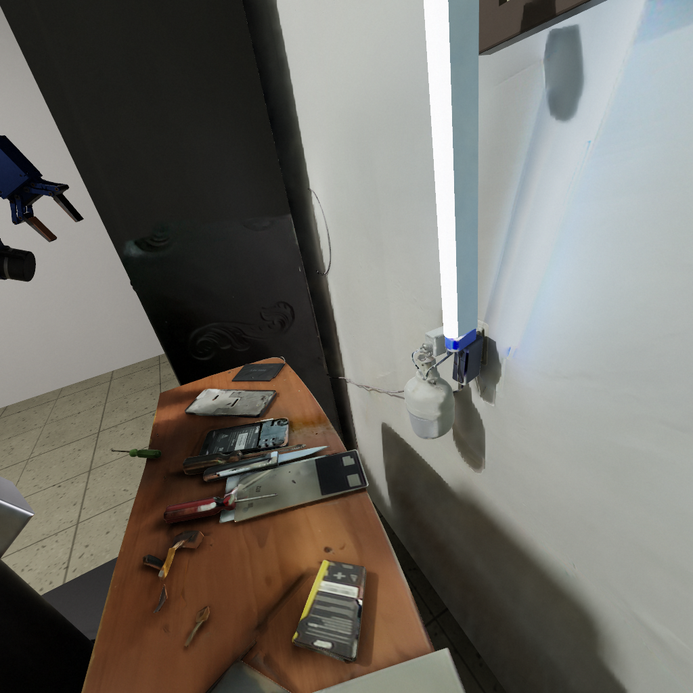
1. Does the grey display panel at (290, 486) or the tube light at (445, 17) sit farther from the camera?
The grey display panel is further.
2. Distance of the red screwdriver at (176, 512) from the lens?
Depth: 39.6 cm.
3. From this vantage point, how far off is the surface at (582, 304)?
Roughly 32.7 cm from the viewpoint.
